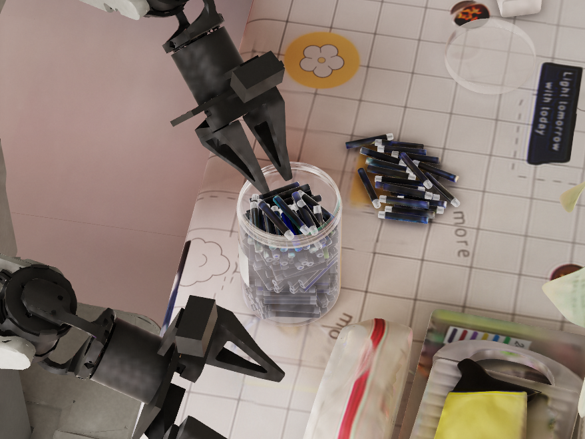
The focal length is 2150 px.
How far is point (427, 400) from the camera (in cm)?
201.0
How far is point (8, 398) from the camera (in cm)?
248.3
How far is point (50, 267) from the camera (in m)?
1.83
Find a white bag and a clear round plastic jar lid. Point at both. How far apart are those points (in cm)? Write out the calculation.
White bag: pixel (345, 396), depth ≈ 196.6 cm
Clear round plastic jar lid: pixel (508, 62), depth ≈ 232.9 cm
Gap across the image ≈ 37.2 cm
Depth gap = 232.9 − 196.6 = 36.3 cm
Total distance = √(gap across the image² + depth gap²) = √(37.2² + 36.3²) = 52.0 cm
